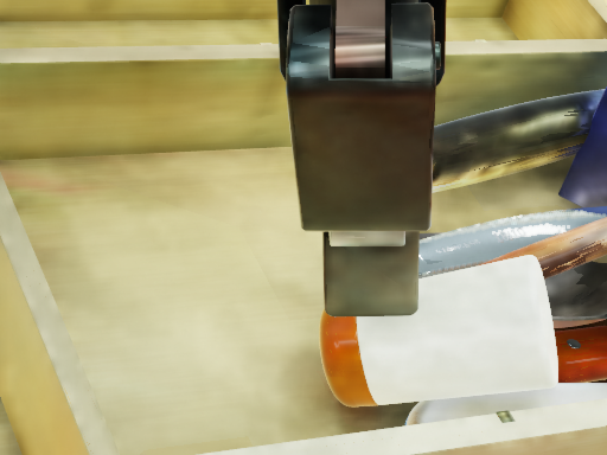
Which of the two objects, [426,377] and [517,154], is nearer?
[426,377]

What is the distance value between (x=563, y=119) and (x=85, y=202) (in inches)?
5.74

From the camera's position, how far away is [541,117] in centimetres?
51.2

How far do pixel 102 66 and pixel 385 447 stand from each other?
145 mm

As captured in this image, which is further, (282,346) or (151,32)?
(151,32)

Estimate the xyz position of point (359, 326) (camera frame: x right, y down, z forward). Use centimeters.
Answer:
(1.4, 2.4, 42.6)

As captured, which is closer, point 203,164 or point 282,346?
point 282,346

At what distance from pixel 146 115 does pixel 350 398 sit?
111mm

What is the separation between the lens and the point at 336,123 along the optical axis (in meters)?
0.324

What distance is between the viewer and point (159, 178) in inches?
19.45

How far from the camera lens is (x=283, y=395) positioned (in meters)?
0.441

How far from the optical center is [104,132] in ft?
1.604

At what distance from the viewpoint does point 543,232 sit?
48.5 cm

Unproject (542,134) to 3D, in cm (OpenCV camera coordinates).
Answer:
(7.1, -2.8, 51.4)

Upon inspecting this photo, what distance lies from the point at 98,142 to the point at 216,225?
0.136 feet

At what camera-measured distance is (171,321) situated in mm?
450

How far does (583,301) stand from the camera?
491 millimetres

